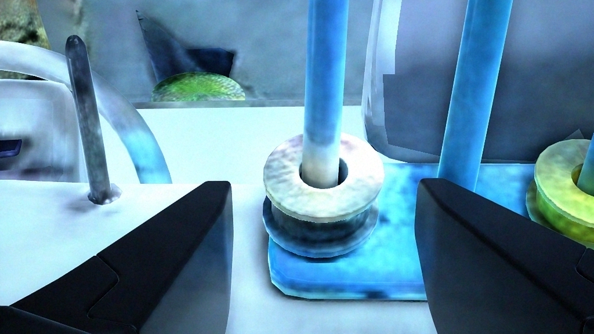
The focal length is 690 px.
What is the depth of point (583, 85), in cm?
13.3
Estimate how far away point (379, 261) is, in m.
0.128
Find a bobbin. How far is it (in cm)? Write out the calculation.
Location: (328, 214)
Opposite edges: (266, 195), (378, 195)
Size in the image = 378 - 266 = 112 px
Real size ≈ 2.0 cm
Depth = focal length × real size / size in the image = 690 × 2.0 / 112 = 12.3 cm
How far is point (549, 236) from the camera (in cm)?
8.2
